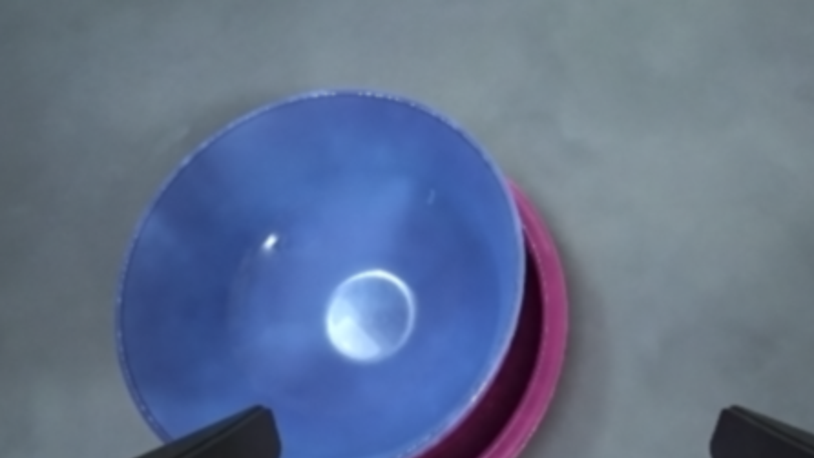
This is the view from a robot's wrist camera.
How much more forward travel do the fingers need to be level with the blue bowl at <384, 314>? 14.3 centimetres
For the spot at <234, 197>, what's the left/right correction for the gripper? left by 10.5 centimetres
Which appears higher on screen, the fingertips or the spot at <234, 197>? the spot at <234, 197>
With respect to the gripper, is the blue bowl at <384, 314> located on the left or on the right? left
